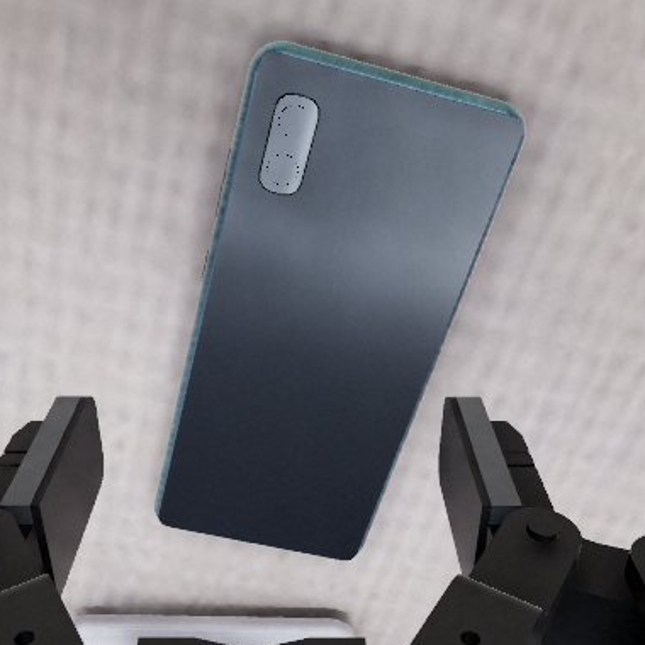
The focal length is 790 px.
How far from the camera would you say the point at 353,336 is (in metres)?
0.236

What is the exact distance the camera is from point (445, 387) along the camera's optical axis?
0.845 feet

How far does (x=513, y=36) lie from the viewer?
0.209 metres

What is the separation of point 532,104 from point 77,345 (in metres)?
0.151

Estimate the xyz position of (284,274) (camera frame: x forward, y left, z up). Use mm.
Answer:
(226, 11, 14)

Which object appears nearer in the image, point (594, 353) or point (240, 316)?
point (240, 316)

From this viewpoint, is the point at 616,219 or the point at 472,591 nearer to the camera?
the point at 472,591

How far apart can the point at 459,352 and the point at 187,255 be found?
9.0 centimetres

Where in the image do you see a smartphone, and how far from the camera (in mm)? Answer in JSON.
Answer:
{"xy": [333, 233], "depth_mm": 221}

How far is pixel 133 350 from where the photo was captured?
0.248 m

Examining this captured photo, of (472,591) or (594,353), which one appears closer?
(472,591)

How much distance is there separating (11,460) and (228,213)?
96 millimetres

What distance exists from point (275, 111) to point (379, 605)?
192 millimetres

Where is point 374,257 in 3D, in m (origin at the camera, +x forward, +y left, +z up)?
(0.224, -0.014, 0.018)

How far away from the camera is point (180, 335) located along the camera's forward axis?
246 millimetres

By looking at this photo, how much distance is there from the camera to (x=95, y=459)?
16.4 cm

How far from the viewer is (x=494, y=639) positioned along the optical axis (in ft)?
0.324

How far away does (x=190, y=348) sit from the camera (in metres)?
0.238
